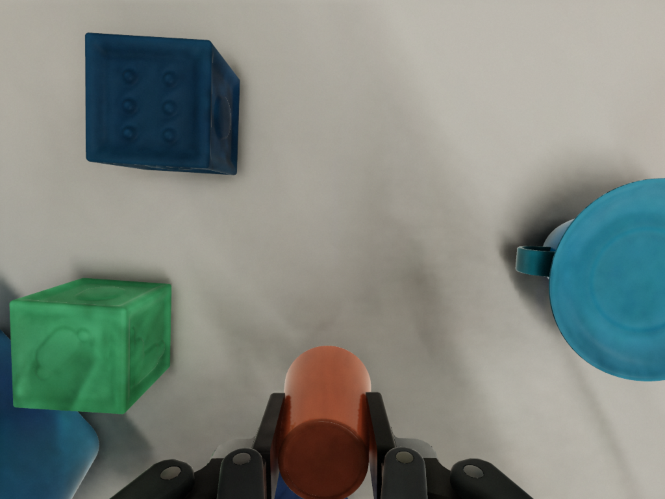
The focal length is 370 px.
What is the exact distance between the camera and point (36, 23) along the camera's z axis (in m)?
0.208

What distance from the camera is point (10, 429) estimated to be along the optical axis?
0.624 feet

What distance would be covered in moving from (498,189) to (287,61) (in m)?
0.144

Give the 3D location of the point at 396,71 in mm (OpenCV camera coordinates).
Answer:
(37, -102, 213)

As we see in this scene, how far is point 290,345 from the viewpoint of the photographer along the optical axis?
9.21 inches

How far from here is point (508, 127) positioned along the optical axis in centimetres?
21.8

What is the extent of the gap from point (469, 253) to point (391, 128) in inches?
3.47

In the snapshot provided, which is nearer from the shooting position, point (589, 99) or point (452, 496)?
point (452, 496)

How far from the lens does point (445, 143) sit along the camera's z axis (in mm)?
219

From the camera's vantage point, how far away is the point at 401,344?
235 mm

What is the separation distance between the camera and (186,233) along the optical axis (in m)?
0.224

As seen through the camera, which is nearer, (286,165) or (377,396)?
(377,396)

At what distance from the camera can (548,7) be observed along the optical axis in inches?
8.24

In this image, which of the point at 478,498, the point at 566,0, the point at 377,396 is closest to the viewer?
the point at 478,498

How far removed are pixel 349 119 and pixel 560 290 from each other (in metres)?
0.144

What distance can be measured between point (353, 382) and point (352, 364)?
0.047 ft

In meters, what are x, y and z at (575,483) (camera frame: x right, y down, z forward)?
(0.162, 0.155, 0.248)
